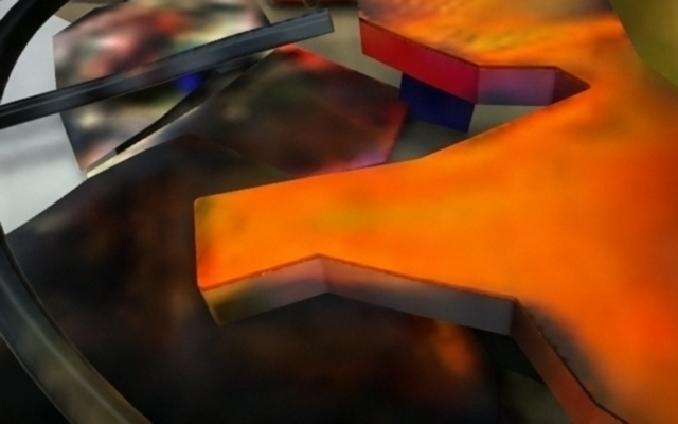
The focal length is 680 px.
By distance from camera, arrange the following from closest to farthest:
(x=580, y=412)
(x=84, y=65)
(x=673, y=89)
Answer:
(x=580, y=412)
(x=673, y=89)
(x=84, y=65)

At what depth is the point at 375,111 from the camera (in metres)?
0.16

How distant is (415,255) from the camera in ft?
0.29

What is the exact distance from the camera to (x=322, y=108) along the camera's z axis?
6.13 inches

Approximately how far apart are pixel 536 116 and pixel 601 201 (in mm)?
20

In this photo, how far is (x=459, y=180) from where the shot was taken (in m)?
0.10

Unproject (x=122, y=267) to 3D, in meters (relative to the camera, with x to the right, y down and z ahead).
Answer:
(-0.034, 0.009, 0.108)

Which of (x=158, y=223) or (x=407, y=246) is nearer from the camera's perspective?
(x=407, y=246)

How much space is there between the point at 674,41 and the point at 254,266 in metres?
0.11

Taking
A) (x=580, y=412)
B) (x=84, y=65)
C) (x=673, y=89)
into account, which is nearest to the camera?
(x=580, y=412)

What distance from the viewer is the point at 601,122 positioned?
0.337ft

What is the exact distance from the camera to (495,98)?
12.3 cm

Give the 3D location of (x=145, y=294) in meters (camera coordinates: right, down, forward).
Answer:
(-0.030, 0.013, 0.105)

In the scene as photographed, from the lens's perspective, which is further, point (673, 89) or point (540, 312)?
point (673, 89)

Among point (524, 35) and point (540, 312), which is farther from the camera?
point (524, 35)

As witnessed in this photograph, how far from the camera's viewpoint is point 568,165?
0.10 meters

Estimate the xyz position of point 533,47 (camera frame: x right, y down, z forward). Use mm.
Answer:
(34, -29, 121)

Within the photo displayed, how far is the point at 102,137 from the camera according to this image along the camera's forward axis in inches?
5.77

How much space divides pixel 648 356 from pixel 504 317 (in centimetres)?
1.8

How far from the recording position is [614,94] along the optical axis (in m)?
0.11
